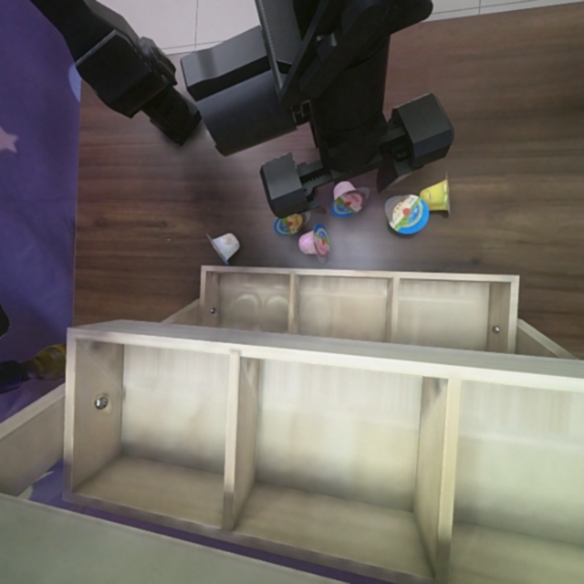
Subtracting the depth of the yellow jelly cup located at (441,191) from that of the spot at (213,217) gives 98 mm.
The front-to-back separation from the spot at (313,378) back to the oil bottle located at (46,359) is 110 mm.
The depth of the white jelly cup located at (225,250) is 386 mm.
The direct distance between the pink jelly cup located at (350,197) and the white jelly cup located at (225,250) works out to 192 mm.
distance from the yellow jelly cup located at (441,191) to the spot at (397,535) is roughly 346 mm
